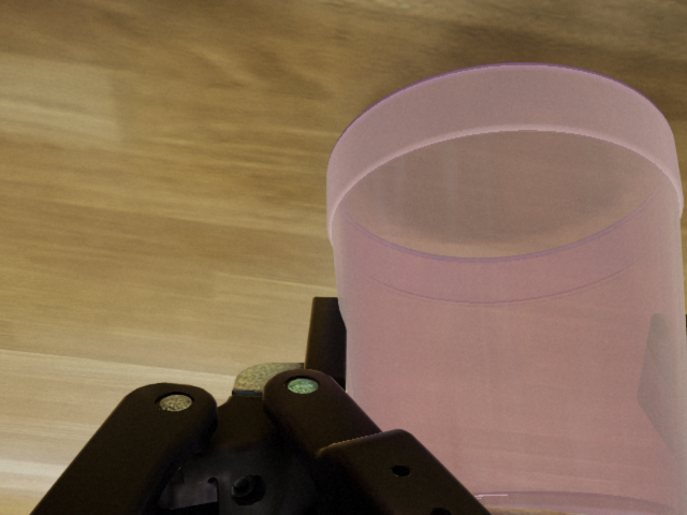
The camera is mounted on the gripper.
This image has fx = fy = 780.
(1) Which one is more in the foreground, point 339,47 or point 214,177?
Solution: Point 339,47
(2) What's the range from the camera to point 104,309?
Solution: 10 inches
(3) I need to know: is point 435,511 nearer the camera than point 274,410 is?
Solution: Yep
